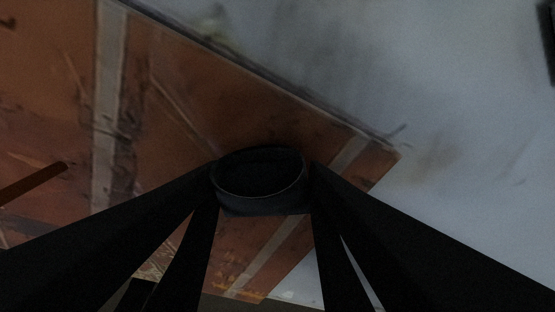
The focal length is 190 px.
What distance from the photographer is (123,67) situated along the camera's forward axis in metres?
0.075

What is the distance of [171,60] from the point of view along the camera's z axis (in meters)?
0.073

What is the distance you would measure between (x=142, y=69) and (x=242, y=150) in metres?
0.051

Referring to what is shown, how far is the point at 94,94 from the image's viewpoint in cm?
7.9

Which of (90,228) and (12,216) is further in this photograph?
(12,216)

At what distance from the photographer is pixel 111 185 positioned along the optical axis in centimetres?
10.4

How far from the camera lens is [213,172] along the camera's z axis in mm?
70

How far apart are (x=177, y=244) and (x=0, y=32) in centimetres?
12.7

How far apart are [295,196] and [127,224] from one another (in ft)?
0.159

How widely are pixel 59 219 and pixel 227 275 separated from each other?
4.53 inches

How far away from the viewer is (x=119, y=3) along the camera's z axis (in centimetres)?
6.8

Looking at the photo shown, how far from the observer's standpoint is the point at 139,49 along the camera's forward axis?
7.1 cm

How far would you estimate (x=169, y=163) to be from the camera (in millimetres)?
97

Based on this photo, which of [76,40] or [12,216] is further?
[12,216]

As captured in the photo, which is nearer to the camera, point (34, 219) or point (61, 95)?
point (61, 95)

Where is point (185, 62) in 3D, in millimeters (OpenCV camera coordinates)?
(-36, -37, 74)

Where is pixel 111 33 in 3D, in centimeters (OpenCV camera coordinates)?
(-6.1, -4.5, 6.9)

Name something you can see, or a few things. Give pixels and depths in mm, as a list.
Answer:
- dark sleeve [251, 190]: 85 mm
